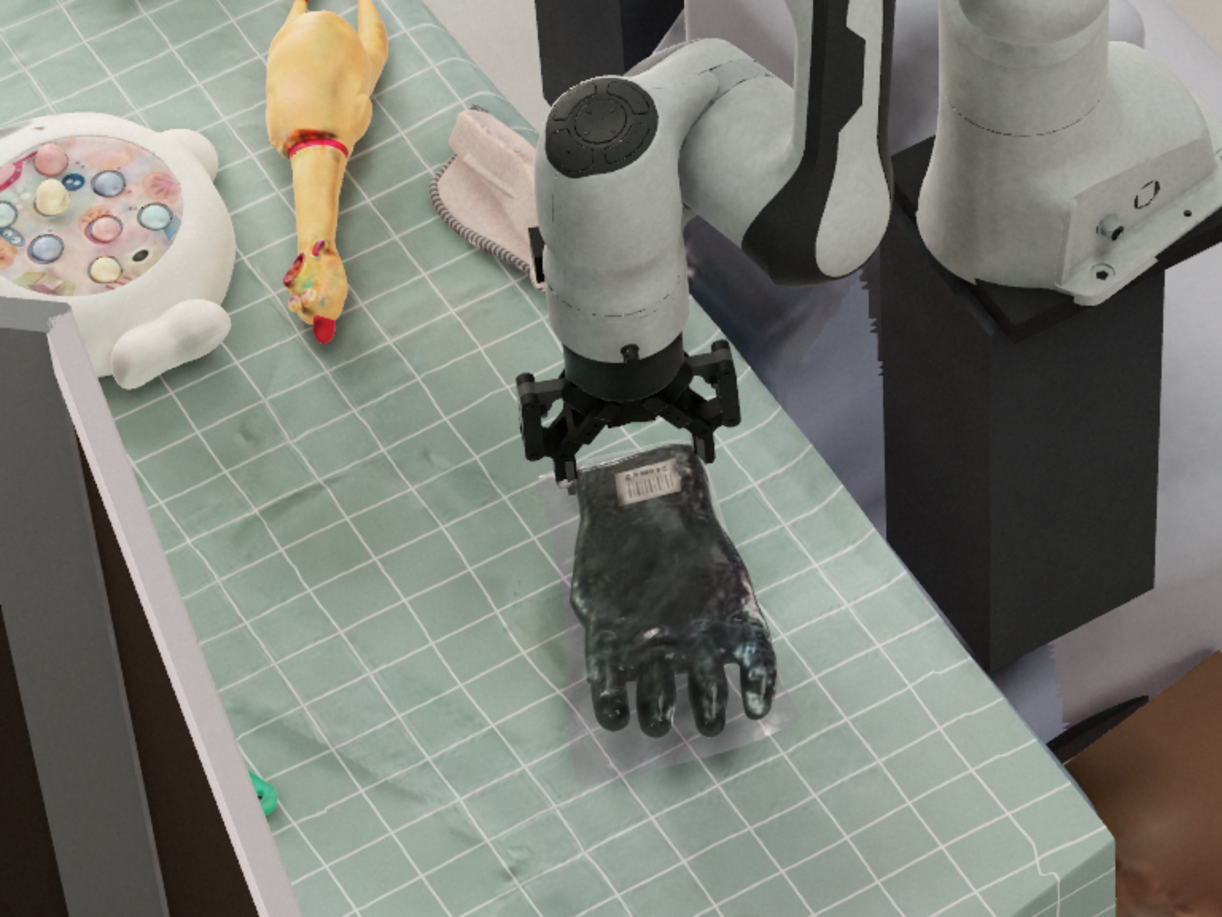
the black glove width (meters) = 0.12
